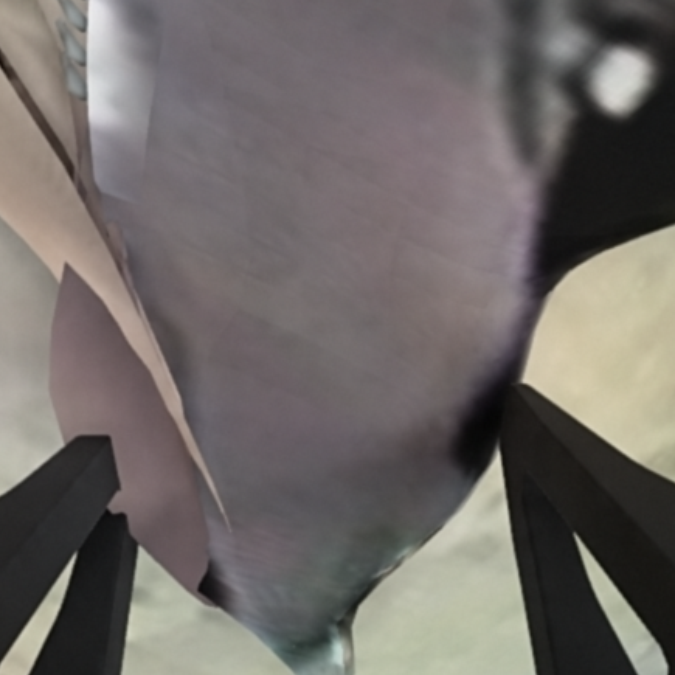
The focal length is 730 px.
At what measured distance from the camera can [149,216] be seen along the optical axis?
0.09 m

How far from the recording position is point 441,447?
12.1 cm

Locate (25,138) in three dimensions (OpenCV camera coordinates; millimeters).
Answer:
(-35, -21, 74)

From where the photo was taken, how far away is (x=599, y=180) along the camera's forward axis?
0.322 ft

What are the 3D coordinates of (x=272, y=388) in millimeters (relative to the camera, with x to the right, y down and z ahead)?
(-10, 8, 109)

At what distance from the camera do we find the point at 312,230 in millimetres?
97

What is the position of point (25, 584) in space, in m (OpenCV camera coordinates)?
(-0.033, 0.028, 0.072)

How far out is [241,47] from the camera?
0.08m

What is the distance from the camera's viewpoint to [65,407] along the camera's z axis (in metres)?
0.10

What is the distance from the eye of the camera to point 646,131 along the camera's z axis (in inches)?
3.74

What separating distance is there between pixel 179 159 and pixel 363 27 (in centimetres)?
2.9

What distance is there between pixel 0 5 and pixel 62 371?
5.0cm

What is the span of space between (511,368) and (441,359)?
0.044 feet

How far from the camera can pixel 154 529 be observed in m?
0.11

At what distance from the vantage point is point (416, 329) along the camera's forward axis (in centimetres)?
10.9
